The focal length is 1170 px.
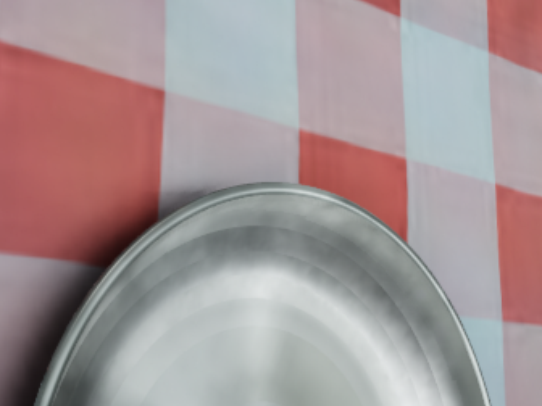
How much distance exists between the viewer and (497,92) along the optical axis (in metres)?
0.34

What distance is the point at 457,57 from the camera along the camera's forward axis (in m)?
0.33

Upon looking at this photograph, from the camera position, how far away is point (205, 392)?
245 mm

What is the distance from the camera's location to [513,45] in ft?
1.17

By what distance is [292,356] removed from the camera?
0.26 m

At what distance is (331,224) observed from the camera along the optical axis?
0.27 m

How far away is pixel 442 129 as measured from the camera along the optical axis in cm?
32.2

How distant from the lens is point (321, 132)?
286 millimetres

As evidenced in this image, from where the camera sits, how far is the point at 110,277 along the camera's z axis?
0.21m
